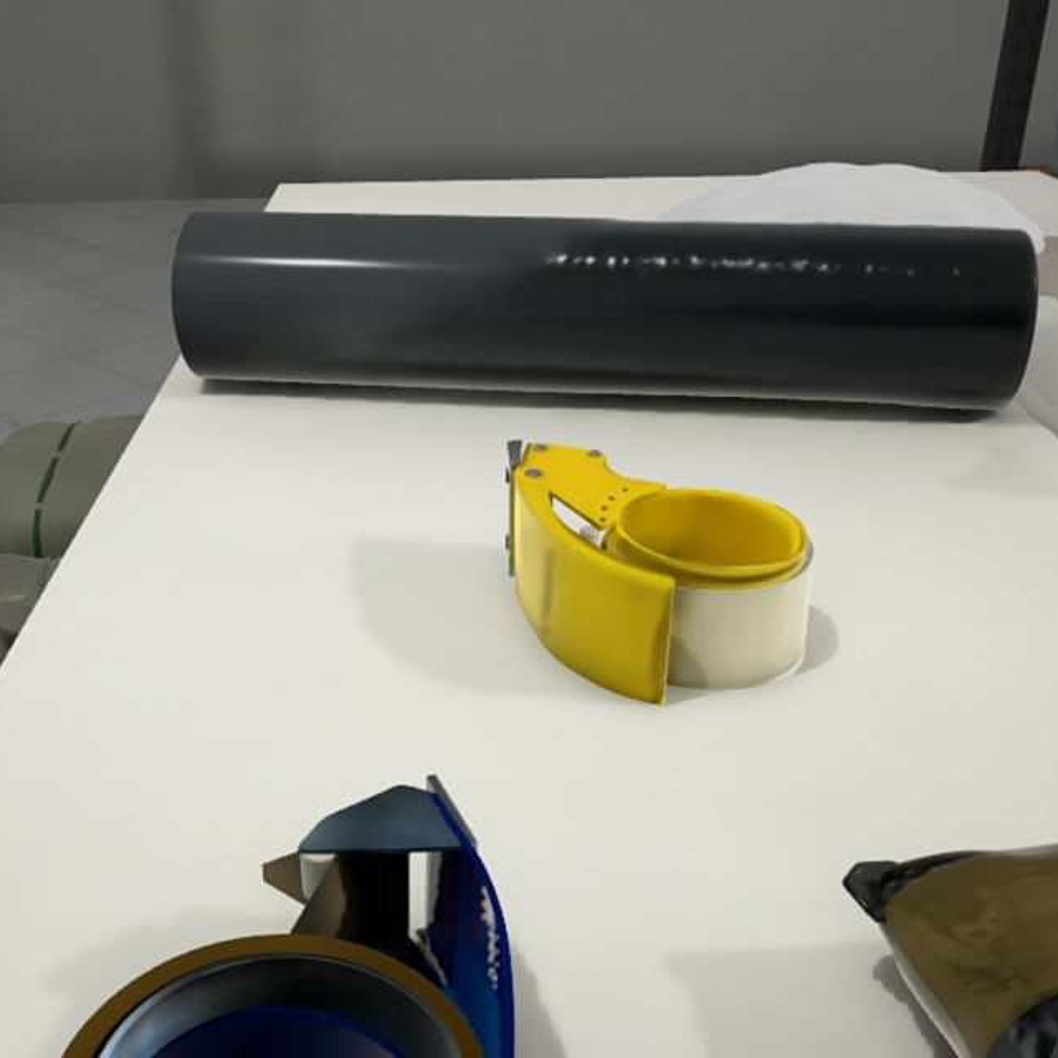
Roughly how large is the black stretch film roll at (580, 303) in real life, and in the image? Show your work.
Physical span ≈ 50.0 cm
Endpoints: (172, 289), (1036, 319)
Apparent span = sqrt((1036 - 172)^2 + (319 - 289)^2) = 865 px
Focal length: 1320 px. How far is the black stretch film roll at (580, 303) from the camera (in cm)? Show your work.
Distance from the camera = focal length * physical span / apparent span = 1320 * 50.0 / 865 = 76.3 cm
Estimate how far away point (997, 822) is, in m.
0.44
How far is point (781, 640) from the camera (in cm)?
51.5
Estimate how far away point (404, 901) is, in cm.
37.2
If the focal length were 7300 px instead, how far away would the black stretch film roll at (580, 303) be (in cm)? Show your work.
Distance from the camera = focal length * physical span / apparent span = 7300 * 50.0 / 865 = 422.0 cm
